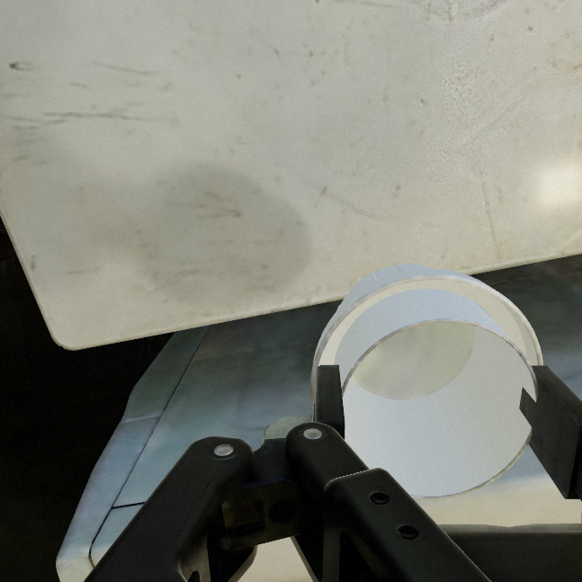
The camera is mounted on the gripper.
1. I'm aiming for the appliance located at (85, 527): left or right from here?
Left.
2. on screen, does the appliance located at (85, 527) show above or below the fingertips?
Below.
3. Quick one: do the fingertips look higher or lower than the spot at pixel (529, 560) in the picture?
Higher.
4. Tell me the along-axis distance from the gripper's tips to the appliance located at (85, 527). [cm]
11.9 centimetres.
